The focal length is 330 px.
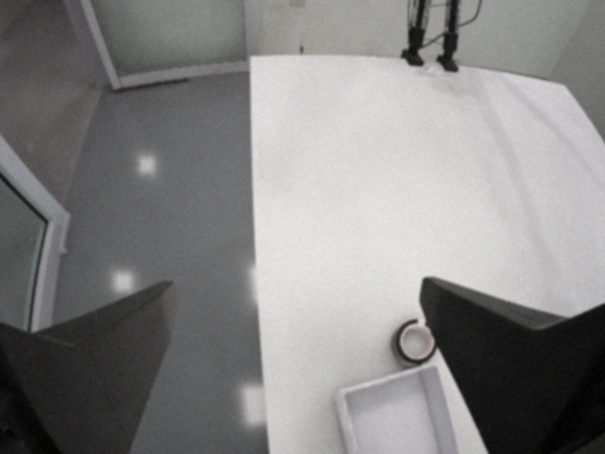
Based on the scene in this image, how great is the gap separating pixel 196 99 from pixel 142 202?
2.124ft

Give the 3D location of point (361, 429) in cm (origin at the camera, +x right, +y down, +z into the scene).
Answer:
(6.7, 22.5, 31.7)

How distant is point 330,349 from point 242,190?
1042mm

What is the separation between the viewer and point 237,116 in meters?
1.517

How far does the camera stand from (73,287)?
106.5 centimetres

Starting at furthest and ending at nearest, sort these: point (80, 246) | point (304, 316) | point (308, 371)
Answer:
1. point (80, 246)
2. point (304, 316)
3. point (308, 371)

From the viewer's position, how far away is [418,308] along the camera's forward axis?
1.278 feet

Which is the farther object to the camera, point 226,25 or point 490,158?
point 226,25

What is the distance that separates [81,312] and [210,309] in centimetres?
52.0

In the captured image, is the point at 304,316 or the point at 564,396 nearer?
the point at 564,396

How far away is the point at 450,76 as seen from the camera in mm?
625

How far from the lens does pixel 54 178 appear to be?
1.286 m

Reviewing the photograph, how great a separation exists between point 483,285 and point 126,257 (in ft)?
3.902

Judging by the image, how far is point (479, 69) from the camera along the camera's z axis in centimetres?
65.8

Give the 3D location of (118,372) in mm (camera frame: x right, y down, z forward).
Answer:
(-44, 36, 66)

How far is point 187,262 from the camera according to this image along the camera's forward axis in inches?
45.83

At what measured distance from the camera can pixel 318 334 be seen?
36.8 cm
